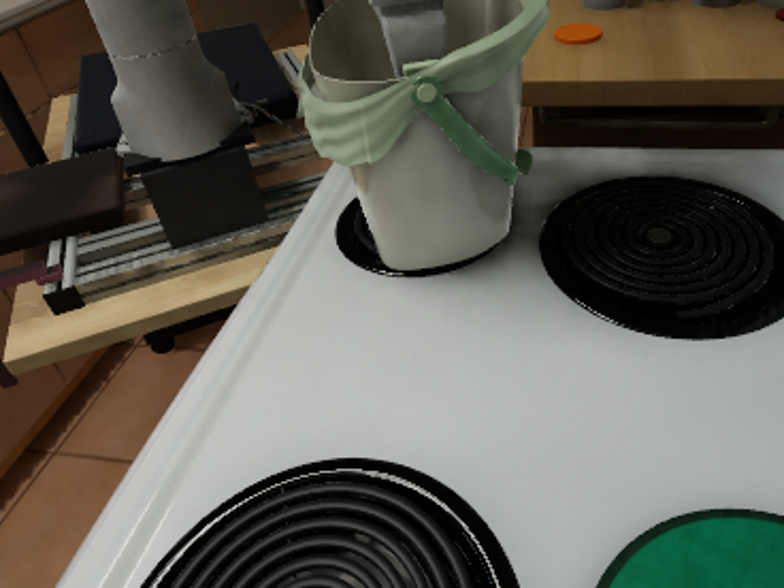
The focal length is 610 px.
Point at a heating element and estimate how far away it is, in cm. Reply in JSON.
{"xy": [652, 197], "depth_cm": 66.0}
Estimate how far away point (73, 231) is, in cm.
92.6
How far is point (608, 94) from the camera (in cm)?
94.5
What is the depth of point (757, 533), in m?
0.352
